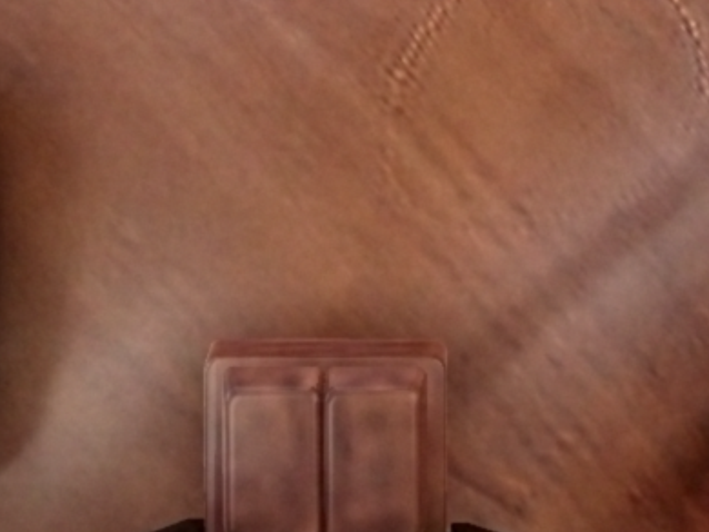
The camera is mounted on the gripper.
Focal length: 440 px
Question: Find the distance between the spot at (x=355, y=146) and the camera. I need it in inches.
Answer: Depth: 3.7in.

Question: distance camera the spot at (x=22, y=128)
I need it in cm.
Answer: It's about 9.2cm away.

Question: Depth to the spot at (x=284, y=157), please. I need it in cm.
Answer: The depth is 9.3cm.

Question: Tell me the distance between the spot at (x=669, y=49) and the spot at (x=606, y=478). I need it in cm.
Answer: Roughly 9.2cm.

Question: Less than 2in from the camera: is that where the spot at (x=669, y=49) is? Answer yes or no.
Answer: no

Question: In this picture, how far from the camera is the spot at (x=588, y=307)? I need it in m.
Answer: Around 0.093m.

